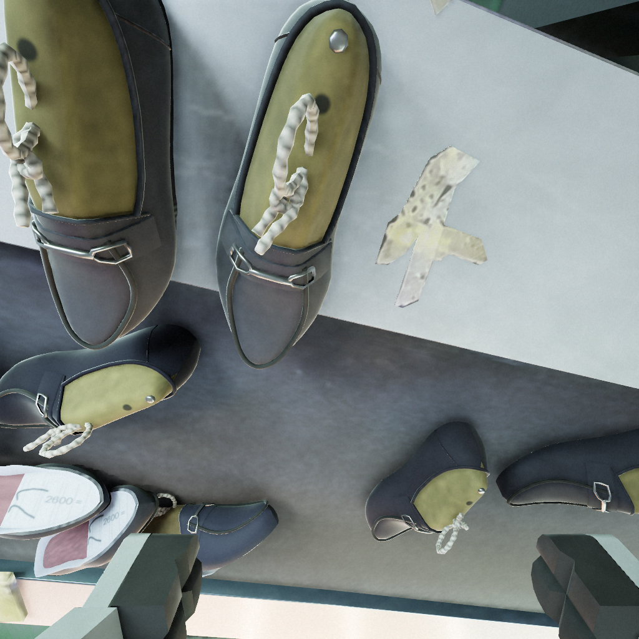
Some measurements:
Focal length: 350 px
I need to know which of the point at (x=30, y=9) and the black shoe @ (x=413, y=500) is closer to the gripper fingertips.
The point at (x=30, y=9).
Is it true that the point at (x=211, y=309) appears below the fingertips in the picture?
No.
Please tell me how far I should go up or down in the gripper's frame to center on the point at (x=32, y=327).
Down: 29 millimeters.
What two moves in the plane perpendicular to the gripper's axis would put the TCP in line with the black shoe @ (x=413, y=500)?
Right: 107 millimeters; down: 263 millimeters.
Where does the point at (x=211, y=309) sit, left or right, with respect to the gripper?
Left.
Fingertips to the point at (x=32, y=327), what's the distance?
410 millimeters.
